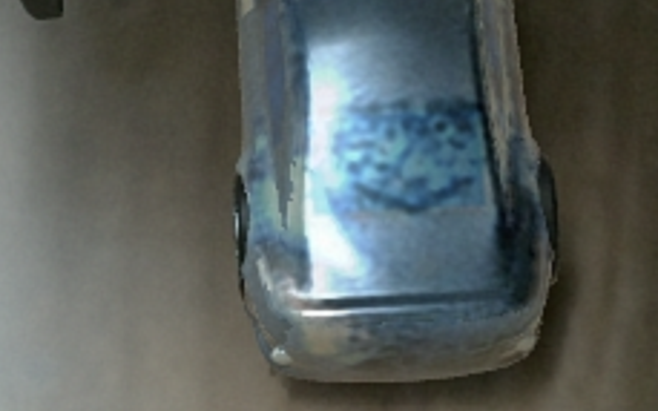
sensor-to-blue grey toy car at (x=377, y=237) distance: 278 mm.
pixel (x=104, y=380) observed depth: 290 mm.
sensor-to-pixel (x=573, y=145) distance: 303 mm.
pixel (x=380, y=35) → the blue grey toy car at (x=377, y=237) length: 21 mm.
pixel (x=228, y=317) → pixel (x=104, y=380) length: 15 mm.
depth reading for pixel (x=228, y=317): 294 mm.
